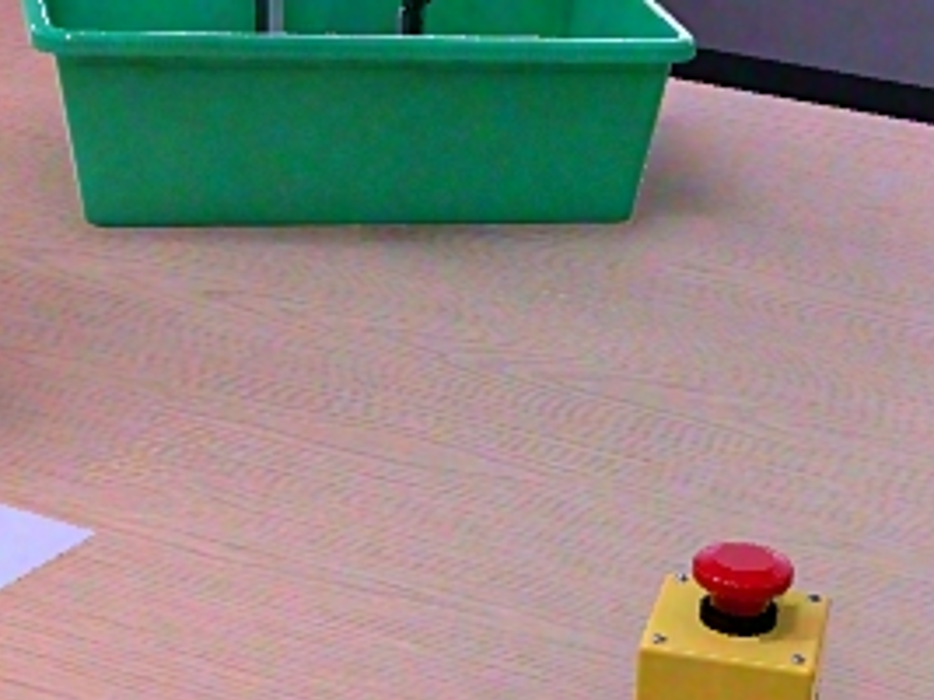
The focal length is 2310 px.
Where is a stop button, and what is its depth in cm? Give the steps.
Pixel: (722, 659)
Opposite edges: (637, 652), (821, 678)
Apparent size = sqrt((821 - 637)**2 + (678 - 652)**2) = 186 px
Real size ~ 7.1 cm
Distance from the camera = focal length * real size / apparent size = 2310 * 7.1 / 186 = 88.2 cm
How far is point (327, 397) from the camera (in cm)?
122.0
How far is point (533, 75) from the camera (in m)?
1.443
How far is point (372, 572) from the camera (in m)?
1.042
